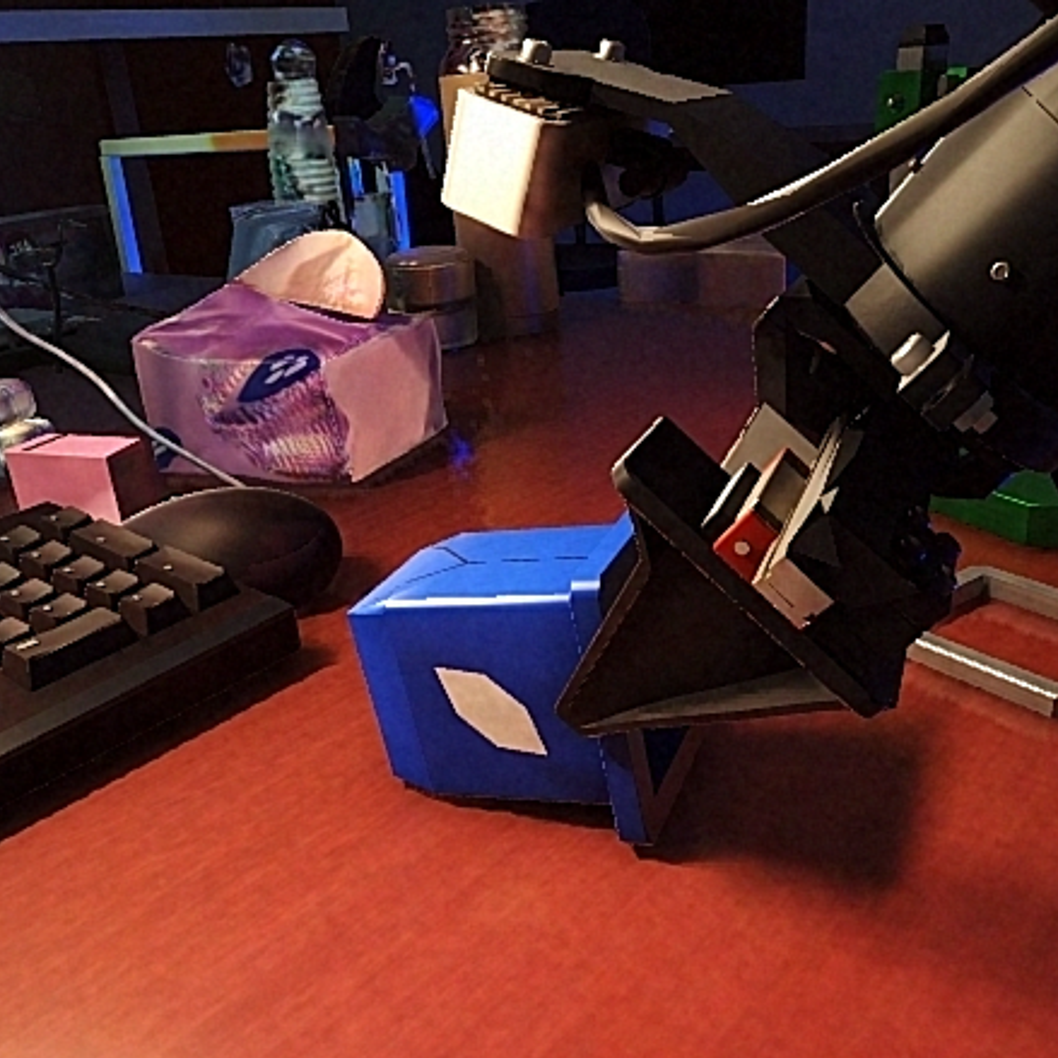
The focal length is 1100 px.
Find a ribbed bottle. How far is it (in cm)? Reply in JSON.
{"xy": [295, 174], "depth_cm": 93.4}
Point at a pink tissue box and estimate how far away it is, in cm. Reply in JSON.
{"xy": [261, 408], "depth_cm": 50.3}
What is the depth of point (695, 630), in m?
0.218
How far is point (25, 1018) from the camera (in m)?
0.228
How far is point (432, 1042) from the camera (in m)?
0.213
